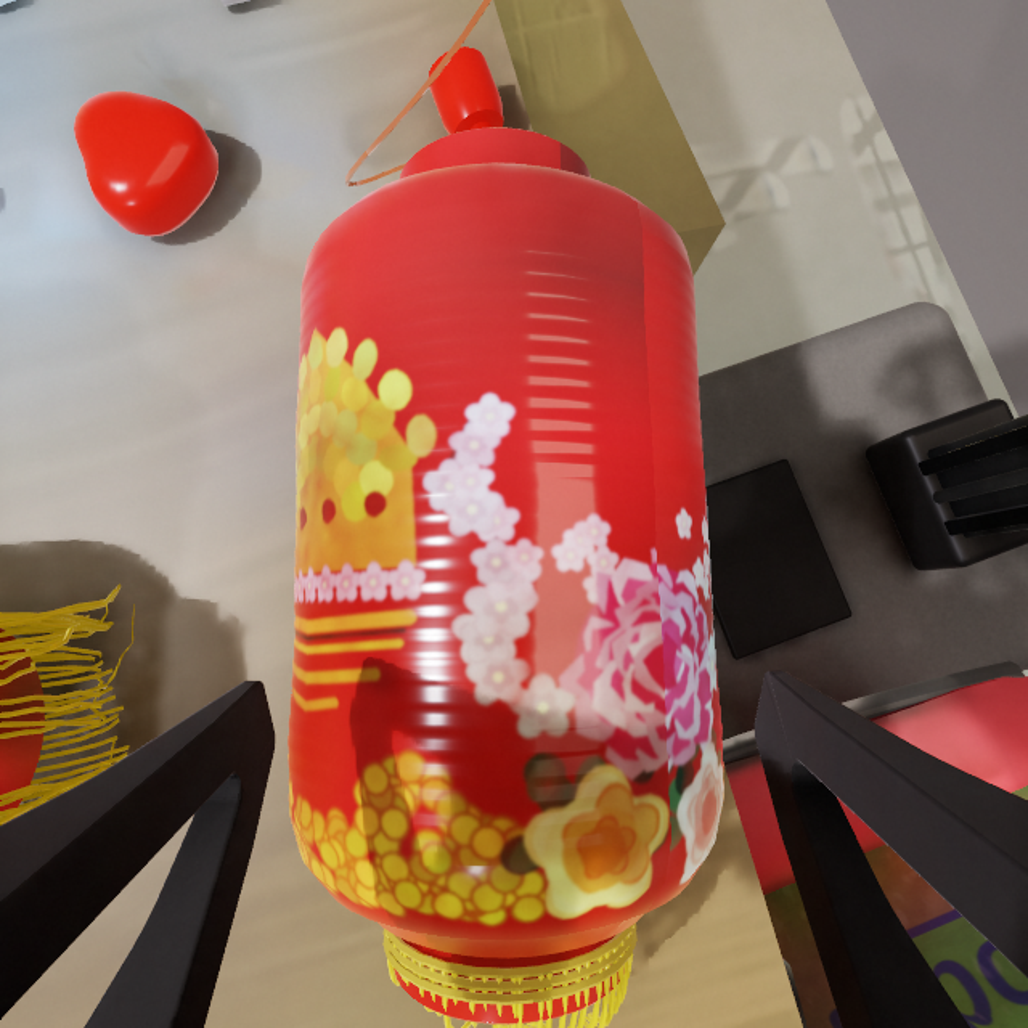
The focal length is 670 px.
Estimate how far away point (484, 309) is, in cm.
13.6
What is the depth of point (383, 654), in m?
0.132
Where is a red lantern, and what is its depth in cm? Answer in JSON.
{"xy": [542, 718], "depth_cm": 12.6}
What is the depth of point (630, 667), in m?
0.133
